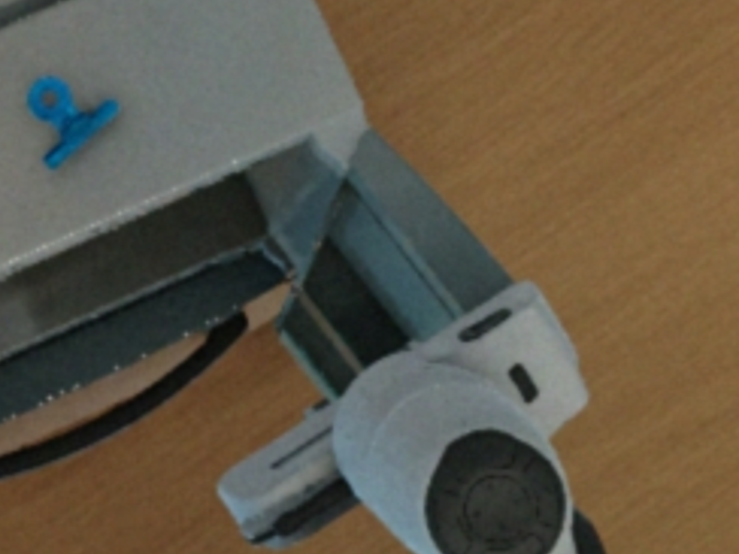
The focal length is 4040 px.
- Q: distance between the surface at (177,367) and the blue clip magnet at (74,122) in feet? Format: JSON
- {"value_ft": 1.4}
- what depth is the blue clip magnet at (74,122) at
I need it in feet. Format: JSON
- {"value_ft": 7.2}
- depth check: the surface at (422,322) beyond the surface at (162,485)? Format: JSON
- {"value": false}
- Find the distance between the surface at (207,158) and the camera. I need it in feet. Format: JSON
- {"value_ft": 7.3}
